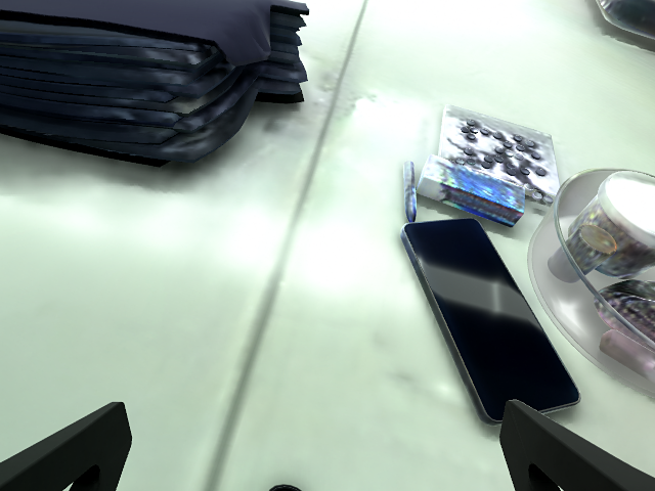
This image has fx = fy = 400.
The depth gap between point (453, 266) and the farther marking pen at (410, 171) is 6.1 cm.
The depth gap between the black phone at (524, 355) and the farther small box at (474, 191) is 7.8 cm.
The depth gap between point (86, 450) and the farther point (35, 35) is 18.7 cm.
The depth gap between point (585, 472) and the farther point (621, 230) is 24.3 cm.
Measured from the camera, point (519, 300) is 30.8 cm away.
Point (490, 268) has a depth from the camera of 32.2 cm.
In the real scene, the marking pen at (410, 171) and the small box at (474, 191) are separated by 6.0 cm, point to point.
